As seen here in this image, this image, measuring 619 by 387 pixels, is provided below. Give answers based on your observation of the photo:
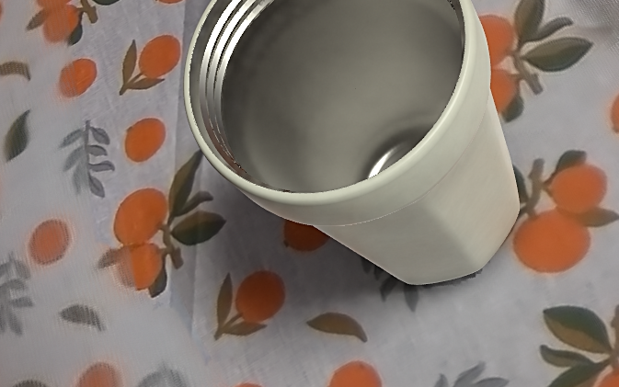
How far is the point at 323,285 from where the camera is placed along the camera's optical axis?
42.5 centimetres

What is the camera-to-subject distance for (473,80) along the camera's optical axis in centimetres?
28.6

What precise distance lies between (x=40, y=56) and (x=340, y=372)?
0.226 meters

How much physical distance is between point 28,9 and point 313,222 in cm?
28.5

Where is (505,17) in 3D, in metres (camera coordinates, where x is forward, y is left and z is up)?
(0.436, -0.081, 0.072)

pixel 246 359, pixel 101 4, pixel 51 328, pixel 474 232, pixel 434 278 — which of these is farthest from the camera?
pixel 101 4

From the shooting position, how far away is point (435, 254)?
36.3cm

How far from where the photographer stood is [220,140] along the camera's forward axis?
0.317 m

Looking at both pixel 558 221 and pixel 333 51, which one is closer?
pixel 333 51

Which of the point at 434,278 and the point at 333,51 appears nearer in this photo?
the point at 333,51

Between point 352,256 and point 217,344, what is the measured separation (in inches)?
2.61

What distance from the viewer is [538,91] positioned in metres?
0.420

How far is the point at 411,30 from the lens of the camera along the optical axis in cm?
35.4

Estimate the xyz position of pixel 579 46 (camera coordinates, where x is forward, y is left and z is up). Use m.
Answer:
(0.420, -0.107, 0.058)

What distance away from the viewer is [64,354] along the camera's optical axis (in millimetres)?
457

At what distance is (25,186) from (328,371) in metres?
0.178

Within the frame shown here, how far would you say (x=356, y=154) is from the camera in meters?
0.412
